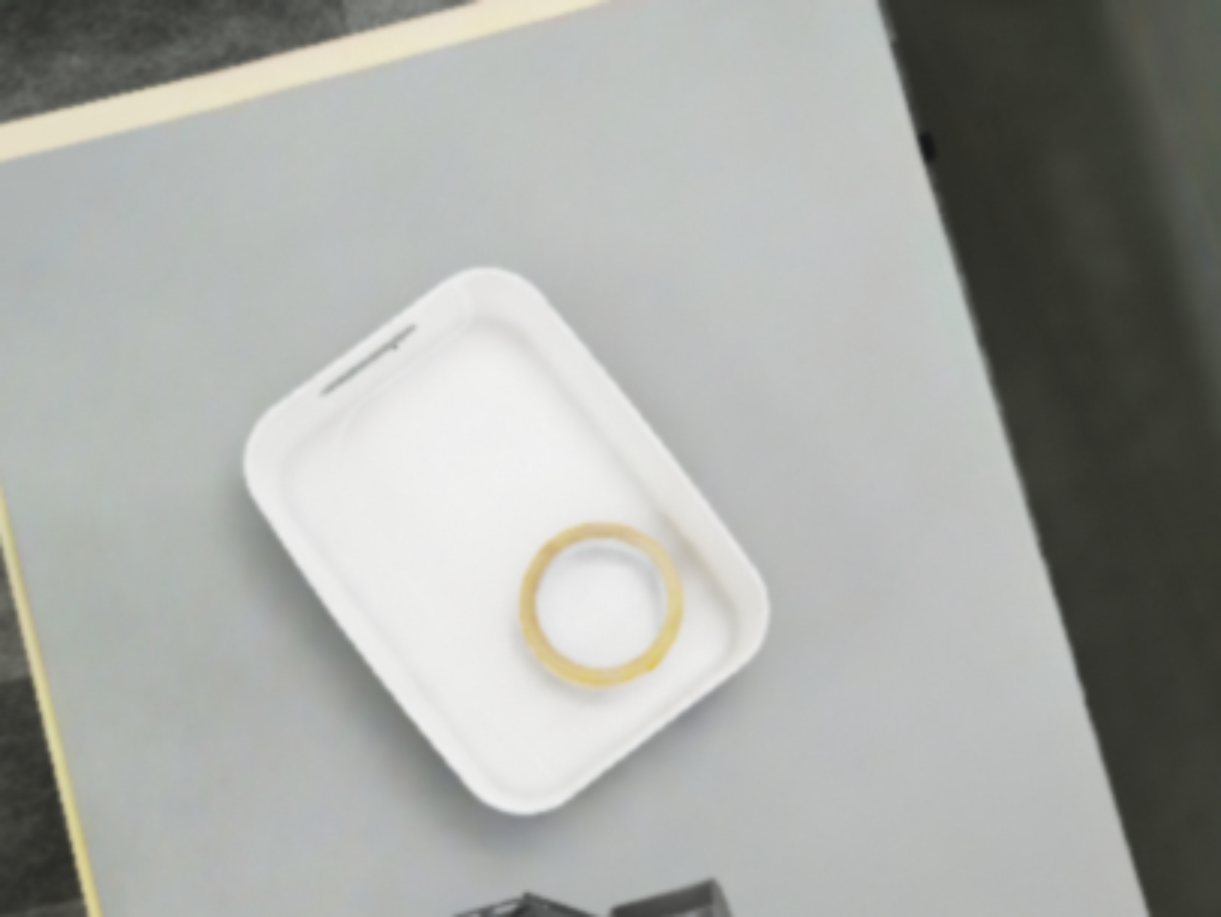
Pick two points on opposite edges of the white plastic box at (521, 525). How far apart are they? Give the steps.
Actual size: about 20.8 cm
Opposite edges: (358, 650), (649, 428)
Size in the image = sqrt((649 - 358)^2 + (650 - 428)^2) = 366 px
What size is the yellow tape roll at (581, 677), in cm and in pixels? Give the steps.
Actual size: about 9.6 cm
Opposite edges: (601, 523), (601, 688)
Size in the image = 688 - 523 = 165 px
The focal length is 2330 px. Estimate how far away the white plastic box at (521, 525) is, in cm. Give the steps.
Depth = focal length * actual size / size in the image = 2330 * 20.8 / 366 = 132.4 cm
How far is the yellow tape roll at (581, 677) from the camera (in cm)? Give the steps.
Depth = focal length * actual size / size in the image = 2330 * 9.6 / 165 = 135.6 cm
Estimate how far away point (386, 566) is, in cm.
139.1
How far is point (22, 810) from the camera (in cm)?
214.6
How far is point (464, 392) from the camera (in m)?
1.407
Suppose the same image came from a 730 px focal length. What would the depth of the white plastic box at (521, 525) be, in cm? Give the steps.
Depth = focal length * actual size / size in the image = 730 * 20.8 / 366 = 41.5 cm
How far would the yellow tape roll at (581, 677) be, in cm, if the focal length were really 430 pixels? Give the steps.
Depth = focal length * actual size / size in the image = 430 * 9.6 / 165 = 25.0 cm
